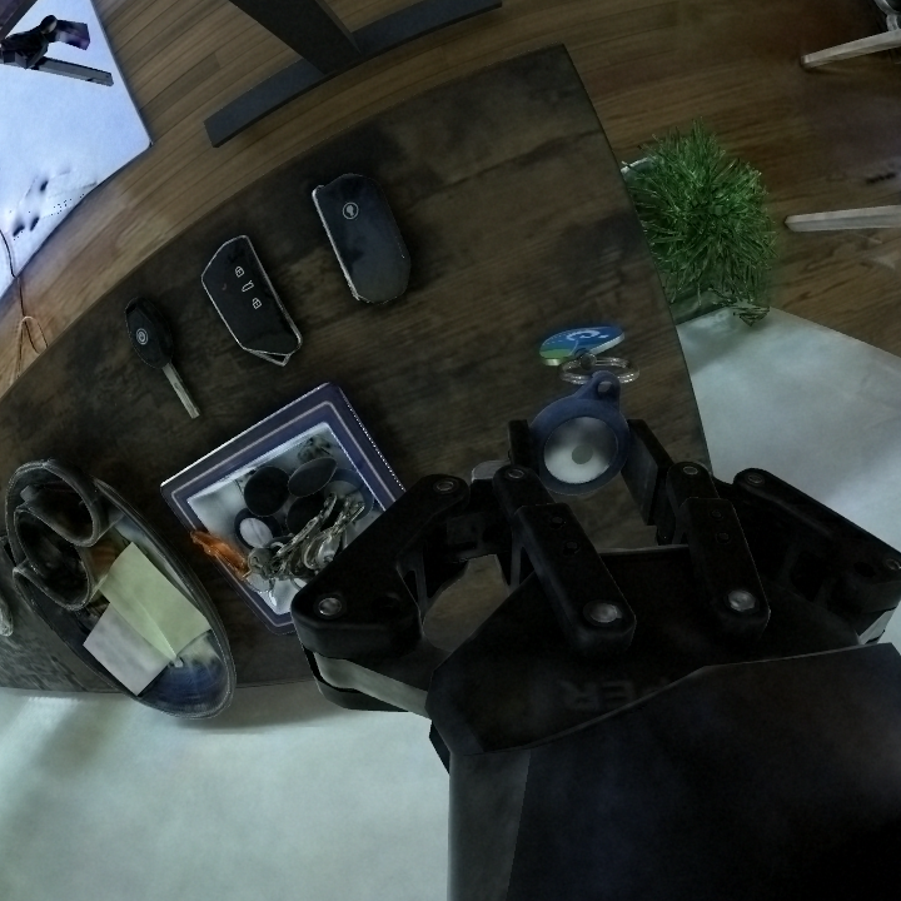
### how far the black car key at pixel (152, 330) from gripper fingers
26.0cm

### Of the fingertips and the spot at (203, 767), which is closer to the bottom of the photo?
the spot at (203, 767)

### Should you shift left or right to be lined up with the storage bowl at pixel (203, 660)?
left

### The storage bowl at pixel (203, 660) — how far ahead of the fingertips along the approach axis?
9.1cm

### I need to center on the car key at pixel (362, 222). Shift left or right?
left

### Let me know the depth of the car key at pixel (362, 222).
22.8cm

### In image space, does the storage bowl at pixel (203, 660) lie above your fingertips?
no

